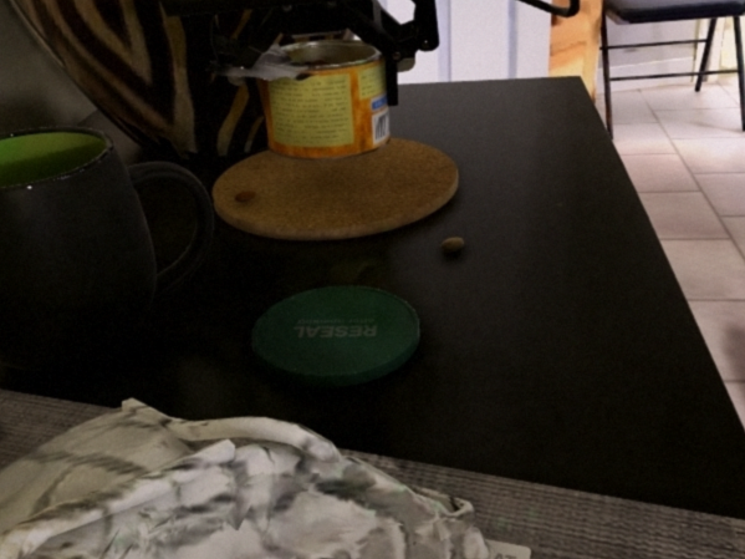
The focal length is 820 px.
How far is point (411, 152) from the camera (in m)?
0.642
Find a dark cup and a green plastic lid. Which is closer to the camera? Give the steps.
Dark cup: pixel (42, 279), depth ≈ 37.1 cm
Green plastic lid: pixel (338, 335), depth ≈ 41.9 cm
Comparison: 37.1 < 41.9
Closer: dark cup
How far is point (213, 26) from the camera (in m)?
0.513
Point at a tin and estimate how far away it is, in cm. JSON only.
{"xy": [327, 121], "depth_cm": 51.8}
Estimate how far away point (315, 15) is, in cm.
48.5
